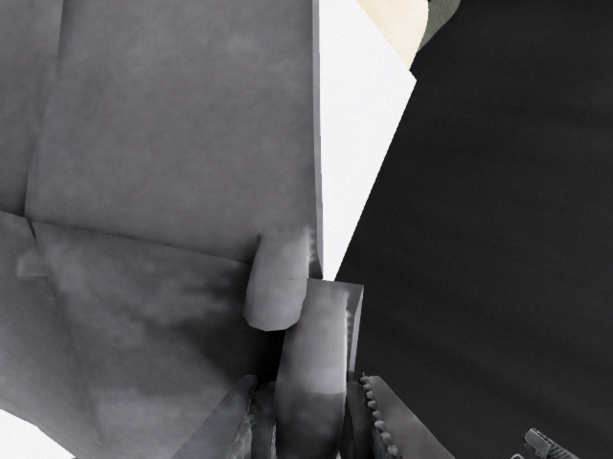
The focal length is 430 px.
Checking: how far is the point at (199, 103) from my camera right now?
It's roughly 10.1 centimeters from the lens.
Is the point at (242, 409) located more distant from the camera compared to the point at (612, 404)?
No.
What's the camera's distance to the point at (276, 163)?
It's about 9.4 centimeters away.
Quick check: how far is the point at (612, 404) from the point at (242, 409)?
Somewhere around 120.9 centimeters.
From the viewpoint of this shot, is the point at (221, 231) under 6.3 centimeters away?
No.
